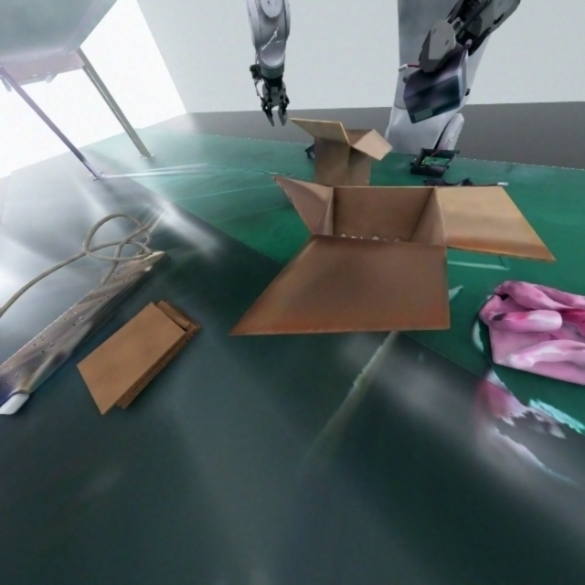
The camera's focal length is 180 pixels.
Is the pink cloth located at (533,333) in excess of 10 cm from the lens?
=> Yes.
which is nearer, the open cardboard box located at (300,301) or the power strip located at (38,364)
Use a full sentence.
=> From the camera's viewpoint, the closer of the open cardboard box located at (300,301) and the power strip located at (38,364) is the open cardboard box.
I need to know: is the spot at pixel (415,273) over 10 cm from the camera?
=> Yes.
